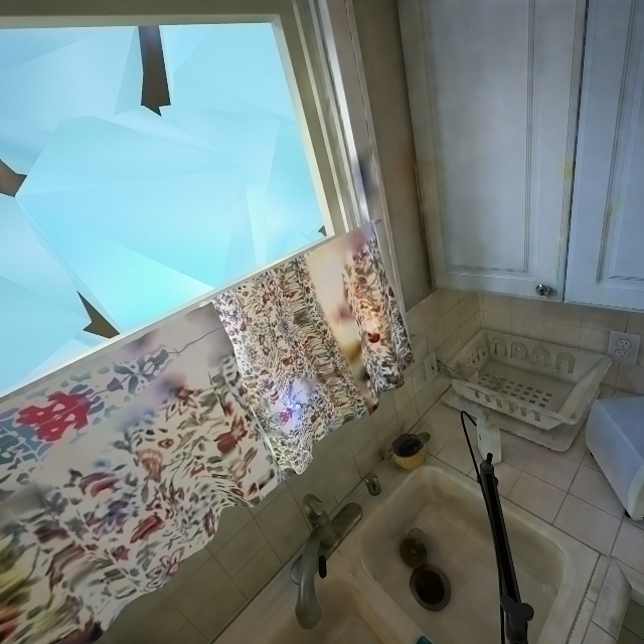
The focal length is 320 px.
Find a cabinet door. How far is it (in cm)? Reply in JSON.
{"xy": [505, 67], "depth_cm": 66.6}
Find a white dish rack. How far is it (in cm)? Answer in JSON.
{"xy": [586, 369], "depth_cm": 110.4}
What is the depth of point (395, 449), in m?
1.09
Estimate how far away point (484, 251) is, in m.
0.89
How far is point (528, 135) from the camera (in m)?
0.69
